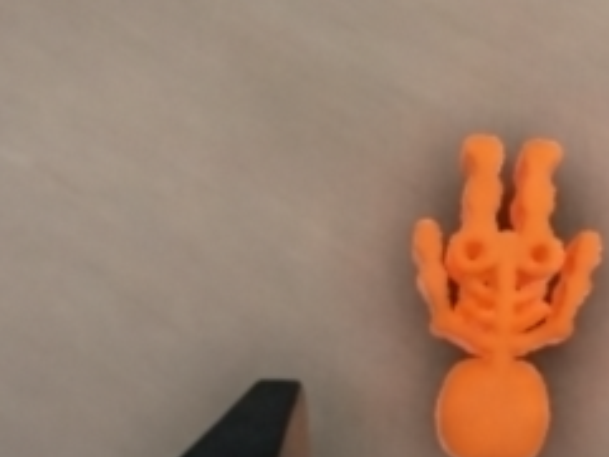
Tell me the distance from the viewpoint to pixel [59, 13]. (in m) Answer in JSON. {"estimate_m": 0.138}
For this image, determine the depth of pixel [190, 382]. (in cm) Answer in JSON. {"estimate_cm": 12.5}
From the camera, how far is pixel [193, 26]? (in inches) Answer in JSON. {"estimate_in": 5.3}
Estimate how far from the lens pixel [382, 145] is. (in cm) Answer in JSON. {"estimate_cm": 12.8}
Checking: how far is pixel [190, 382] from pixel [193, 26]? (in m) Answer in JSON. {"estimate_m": 0.044}
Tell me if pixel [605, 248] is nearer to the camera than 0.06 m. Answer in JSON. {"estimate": false}
